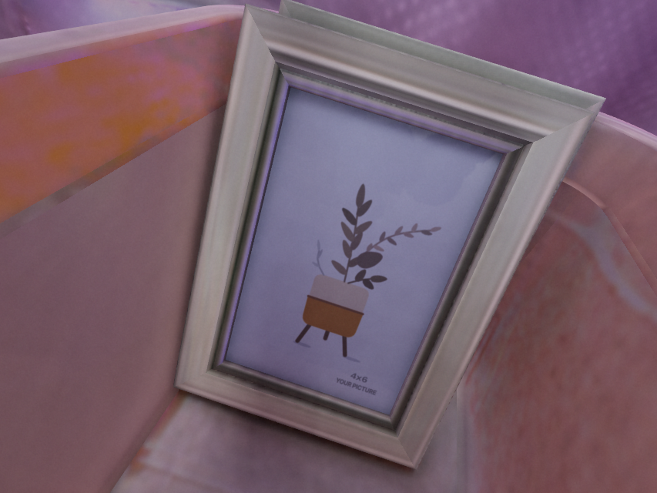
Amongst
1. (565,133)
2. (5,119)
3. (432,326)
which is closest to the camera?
(5,119)

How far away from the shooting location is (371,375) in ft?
0.593

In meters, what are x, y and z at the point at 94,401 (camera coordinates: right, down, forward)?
(-0.088, 0.058, 0.130)

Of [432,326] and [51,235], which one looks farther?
[432,326]

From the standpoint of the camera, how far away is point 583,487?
0.117 metres

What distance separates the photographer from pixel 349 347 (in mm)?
178

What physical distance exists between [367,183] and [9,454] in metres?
0.151

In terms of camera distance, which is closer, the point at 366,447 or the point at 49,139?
the point at 49,139

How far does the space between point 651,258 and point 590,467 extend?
0.079 meters

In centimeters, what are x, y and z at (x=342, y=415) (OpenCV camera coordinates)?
(0.8, 9.1, 18.4)

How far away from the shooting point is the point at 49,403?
10.9cm

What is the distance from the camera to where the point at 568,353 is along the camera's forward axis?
0.479 ft

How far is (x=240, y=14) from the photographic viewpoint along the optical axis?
0.157 metres

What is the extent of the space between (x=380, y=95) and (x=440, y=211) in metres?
0.056

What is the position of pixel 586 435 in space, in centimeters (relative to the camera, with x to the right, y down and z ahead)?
(9.5, 6.9, 12.3)

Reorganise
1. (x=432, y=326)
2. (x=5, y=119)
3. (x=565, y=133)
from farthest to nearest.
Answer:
(x=432, y=326), (x=565, y=133), (x=5, y=119)

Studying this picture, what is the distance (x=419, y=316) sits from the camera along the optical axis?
0.168 metres

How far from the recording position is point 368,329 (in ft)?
0.570

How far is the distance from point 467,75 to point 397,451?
186mm

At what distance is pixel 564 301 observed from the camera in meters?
0.160

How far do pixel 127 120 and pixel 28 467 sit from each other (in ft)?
0.371

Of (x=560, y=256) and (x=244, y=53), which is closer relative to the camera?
(x=244, y=53)

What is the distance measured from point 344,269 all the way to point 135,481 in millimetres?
142
